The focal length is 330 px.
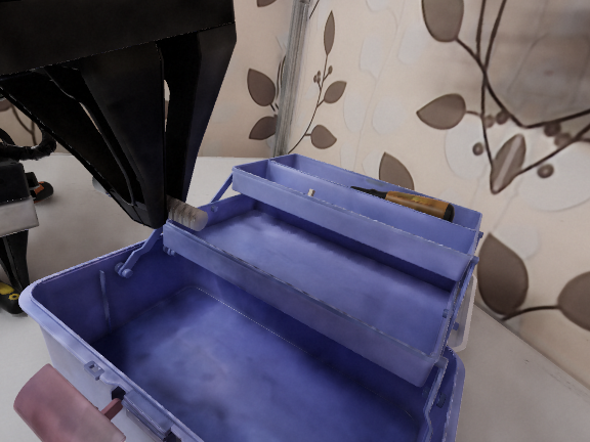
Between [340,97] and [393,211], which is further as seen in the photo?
[340,97]

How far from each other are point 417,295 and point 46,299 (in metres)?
0.279

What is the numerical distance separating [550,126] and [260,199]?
33.0cm

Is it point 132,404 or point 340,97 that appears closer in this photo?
point 132,404

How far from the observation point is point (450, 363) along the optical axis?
22.2cm

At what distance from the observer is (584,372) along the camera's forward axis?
1.113 ft

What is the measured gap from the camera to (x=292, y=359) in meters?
0.288

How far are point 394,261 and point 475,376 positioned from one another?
131 mm

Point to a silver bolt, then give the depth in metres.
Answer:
[187, 211], 0.134 metres

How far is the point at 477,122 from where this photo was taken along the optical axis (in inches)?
16.80

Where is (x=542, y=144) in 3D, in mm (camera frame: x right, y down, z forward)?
(282, -87, 362)

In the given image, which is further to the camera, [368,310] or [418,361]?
[368,310]

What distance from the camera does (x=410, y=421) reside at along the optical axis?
0.822 ft

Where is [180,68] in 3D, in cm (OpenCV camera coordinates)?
(-3.5, -4.7, 10.2)

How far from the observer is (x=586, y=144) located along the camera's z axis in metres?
0.327

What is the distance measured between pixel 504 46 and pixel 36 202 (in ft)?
2.095

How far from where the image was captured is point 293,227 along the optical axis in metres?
0.356

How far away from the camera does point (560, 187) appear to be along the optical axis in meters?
0.349
